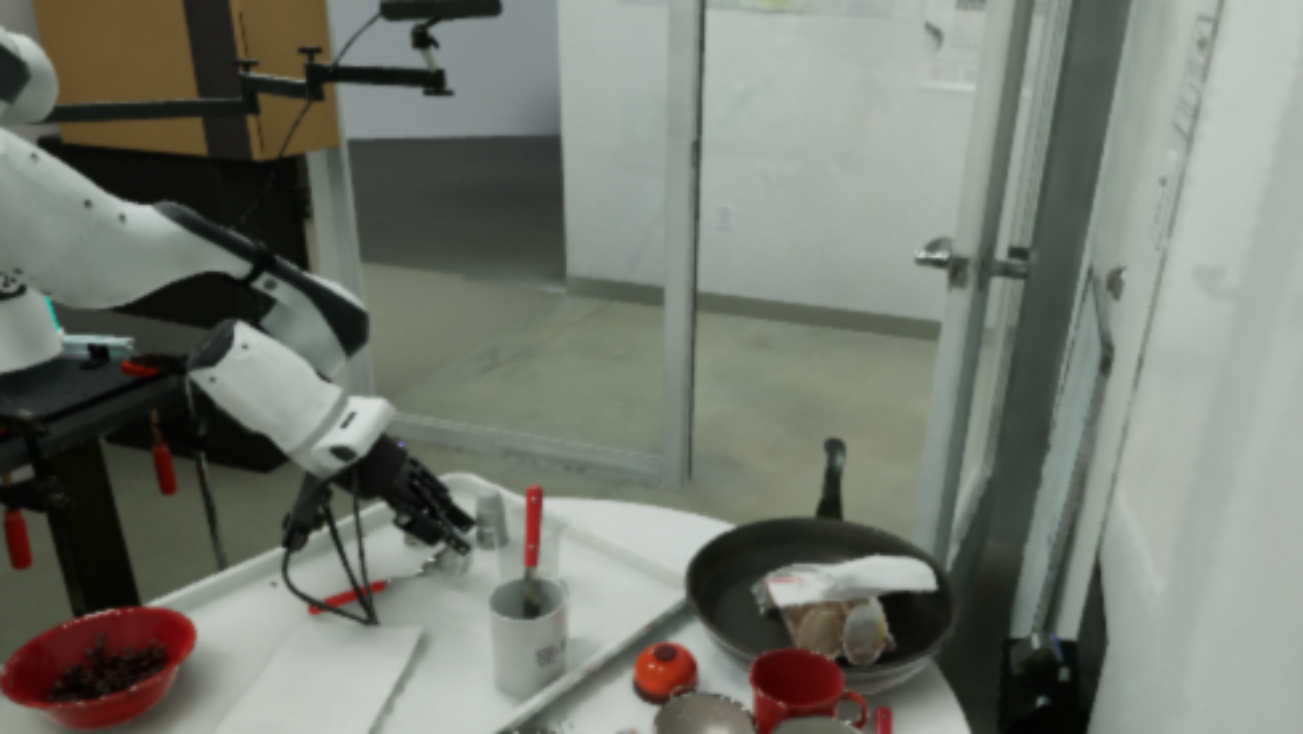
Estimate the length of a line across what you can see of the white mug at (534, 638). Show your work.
Real span ≈ 7.8 cm
Opposite edges: (489, 638), (569, 638)
Span in pixels = 569 − 489 = 80 px
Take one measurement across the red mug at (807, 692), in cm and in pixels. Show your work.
Real span ≈ 9.1 cm
Opposite edges: (752, 710), (845, 681)
Span in pixels = √((845 − 752)² + (710 − 681)²) = 97 px
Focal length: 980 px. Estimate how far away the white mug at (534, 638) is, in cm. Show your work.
Depth = focal length × real span / span in pixels = 980 × 7.8 / 80 = 95.5 cm
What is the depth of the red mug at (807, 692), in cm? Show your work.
Depth = focal length × real span / span in pixels = 980 × 9.1 / 97 = 91.9 cm
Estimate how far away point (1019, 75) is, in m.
1.556
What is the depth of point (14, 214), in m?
0.828
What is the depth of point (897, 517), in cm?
287.9
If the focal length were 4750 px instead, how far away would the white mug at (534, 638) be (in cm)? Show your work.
Depth = focal length × real span / span in pixels = 4750 × 7.8 / 80 = 463.1 cm
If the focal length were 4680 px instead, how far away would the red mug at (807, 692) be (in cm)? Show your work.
Depth = focal length × real span / span in pixels = 4680 × 9.1 / 97 = 439.1 cm
